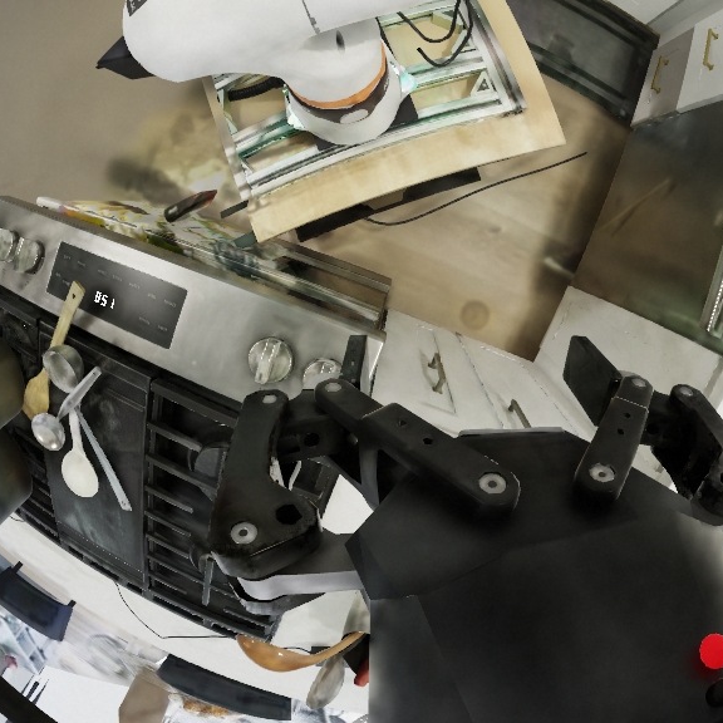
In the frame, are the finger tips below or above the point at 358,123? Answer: below
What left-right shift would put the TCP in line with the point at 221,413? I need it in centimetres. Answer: left: 23.7 centimetres
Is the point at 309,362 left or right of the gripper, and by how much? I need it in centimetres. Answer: left: 12.9 centimetres
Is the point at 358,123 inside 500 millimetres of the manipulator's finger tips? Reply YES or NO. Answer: YES
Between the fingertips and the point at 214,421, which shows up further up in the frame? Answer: the fingertips
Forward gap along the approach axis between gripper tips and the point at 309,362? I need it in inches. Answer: 9.8 inches
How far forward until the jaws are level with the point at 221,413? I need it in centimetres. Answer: 20.5 centimetres
